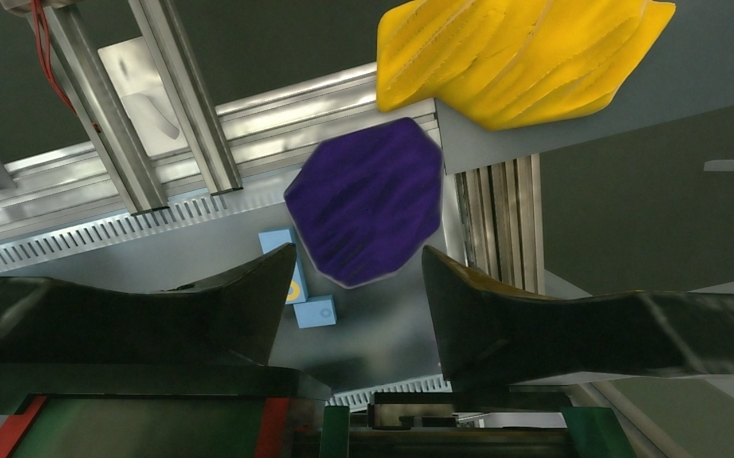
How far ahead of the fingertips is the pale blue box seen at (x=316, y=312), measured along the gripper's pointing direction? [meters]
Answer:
Approximately 0.026 m
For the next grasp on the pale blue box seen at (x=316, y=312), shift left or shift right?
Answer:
Left
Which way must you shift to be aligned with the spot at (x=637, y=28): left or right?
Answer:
Right
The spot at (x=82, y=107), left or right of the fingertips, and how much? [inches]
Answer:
Left: 12.0 in
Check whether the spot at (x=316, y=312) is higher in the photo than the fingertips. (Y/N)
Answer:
N
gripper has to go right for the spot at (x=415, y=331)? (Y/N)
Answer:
Y
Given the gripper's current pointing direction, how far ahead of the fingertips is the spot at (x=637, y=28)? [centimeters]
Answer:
Approximately 21.7 cm
